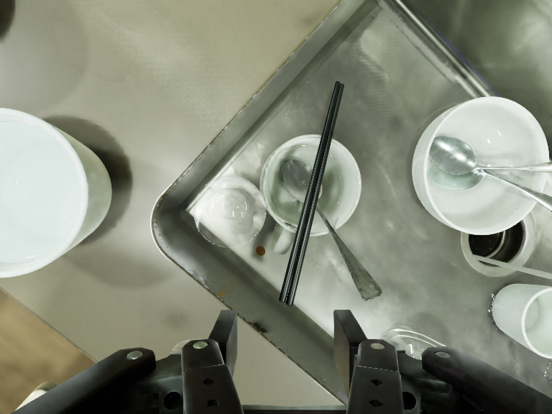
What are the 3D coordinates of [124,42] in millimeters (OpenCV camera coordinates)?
(-109, -118, 265)

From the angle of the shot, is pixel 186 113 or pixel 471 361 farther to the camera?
pixel 186 113

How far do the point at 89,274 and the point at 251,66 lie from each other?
0.196 metres

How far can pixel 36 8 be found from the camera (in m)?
0.257

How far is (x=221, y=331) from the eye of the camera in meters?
0.135

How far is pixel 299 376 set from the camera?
0.295m

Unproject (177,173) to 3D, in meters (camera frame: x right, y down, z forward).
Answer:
(-0.073, -0.025, 0.275)

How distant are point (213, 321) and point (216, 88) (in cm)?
17.7

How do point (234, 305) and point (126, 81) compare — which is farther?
point (234, 305)

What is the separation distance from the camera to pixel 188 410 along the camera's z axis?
0.252ft

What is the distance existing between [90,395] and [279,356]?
8.67 inches

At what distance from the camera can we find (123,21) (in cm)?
26.4

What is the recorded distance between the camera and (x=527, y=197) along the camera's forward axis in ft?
1.525

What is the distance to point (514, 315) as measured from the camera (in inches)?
18.57

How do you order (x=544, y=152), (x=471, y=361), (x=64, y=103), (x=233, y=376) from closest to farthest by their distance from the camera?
(x=471, y=361), (x=64, y=103), (x=233, y=376), (x=544, y=152)

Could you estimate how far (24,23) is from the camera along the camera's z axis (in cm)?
25.6

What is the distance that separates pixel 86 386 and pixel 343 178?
1.254 ft
